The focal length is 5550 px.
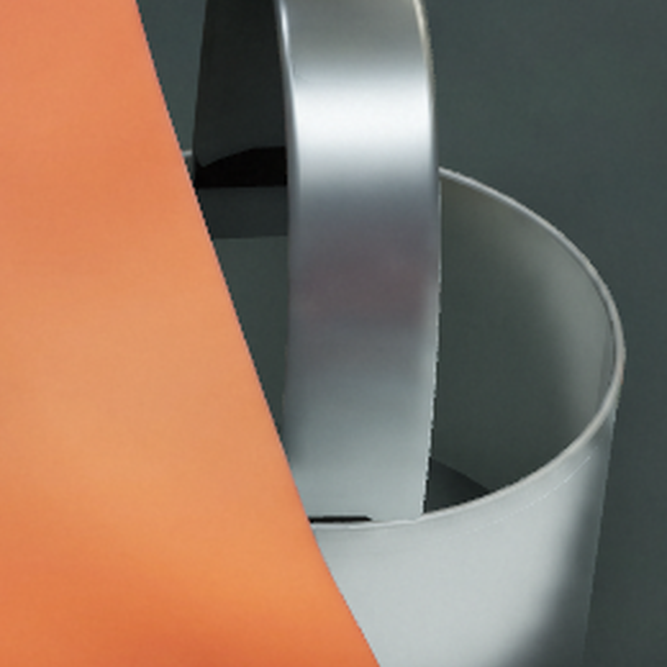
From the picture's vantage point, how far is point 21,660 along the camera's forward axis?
0.348m

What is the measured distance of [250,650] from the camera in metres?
0.351

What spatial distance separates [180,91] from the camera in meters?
0.572

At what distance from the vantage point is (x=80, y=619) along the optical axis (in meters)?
0.351

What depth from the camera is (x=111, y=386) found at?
37.0 cm

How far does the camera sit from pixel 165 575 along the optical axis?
355 millimetres

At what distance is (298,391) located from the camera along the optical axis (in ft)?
1.506

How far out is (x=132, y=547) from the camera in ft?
1.171

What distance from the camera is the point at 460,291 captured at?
514 mm
